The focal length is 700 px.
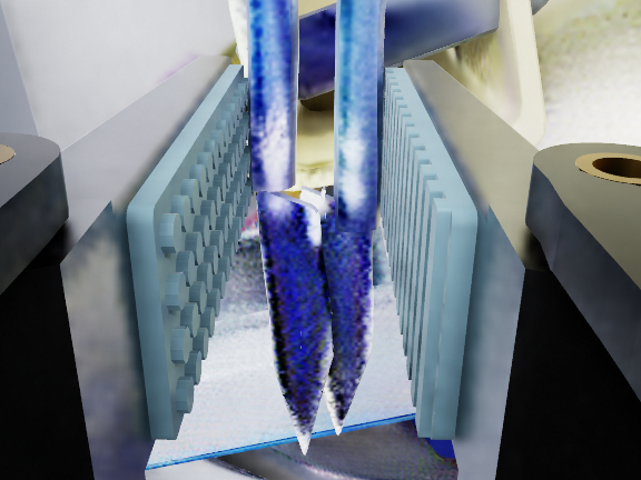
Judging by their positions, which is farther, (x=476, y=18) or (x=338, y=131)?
(x=476, y=18)

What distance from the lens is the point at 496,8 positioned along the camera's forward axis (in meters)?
0.210

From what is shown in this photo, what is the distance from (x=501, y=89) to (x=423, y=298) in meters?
0.175

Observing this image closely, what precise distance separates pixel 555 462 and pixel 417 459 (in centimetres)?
45.6

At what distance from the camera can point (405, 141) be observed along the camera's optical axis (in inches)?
2.95

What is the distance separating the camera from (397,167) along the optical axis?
0.083 metres

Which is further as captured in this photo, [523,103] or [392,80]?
[523,103]

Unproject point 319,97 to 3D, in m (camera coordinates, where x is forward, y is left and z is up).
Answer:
(0.290, 0.000, 0.059)

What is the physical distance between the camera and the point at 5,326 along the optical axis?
0.131 ft

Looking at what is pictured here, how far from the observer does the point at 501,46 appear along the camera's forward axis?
0.214m

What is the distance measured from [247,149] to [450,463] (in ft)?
1.353

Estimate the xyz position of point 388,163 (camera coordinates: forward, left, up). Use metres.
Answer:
(0.096, -0.009, 0.010)

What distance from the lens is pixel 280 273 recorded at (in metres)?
0.114

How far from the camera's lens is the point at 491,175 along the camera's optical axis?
0.057m

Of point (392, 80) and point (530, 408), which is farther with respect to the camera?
point (392, 80)

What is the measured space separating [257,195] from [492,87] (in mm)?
141

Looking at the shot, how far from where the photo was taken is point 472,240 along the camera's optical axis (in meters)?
0.053
